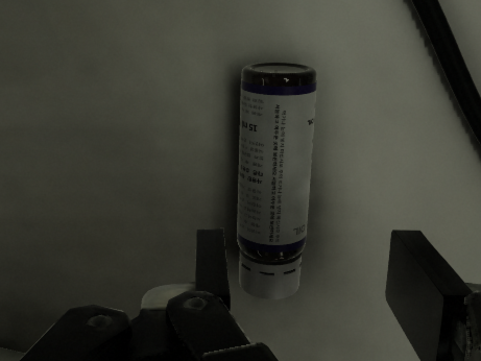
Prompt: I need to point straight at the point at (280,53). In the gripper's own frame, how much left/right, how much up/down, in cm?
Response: Left by 0.2 centimetres and up by 4.9 centimetres.

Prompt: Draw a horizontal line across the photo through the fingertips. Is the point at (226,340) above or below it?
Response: Below.

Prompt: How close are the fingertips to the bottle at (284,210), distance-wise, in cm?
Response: Approximately 3.1 centimetres.

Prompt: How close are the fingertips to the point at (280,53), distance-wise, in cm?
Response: Approximately 7.3 centimetres.

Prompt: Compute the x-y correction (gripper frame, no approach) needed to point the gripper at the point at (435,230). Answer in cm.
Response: Right by 5.8 centimetres and down by 1.6 centimetres.

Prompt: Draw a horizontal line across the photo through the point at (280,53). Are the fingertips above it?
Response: No.

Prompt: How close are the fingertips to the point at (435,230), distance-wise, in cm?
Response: Approximately 8.2 centimetres.

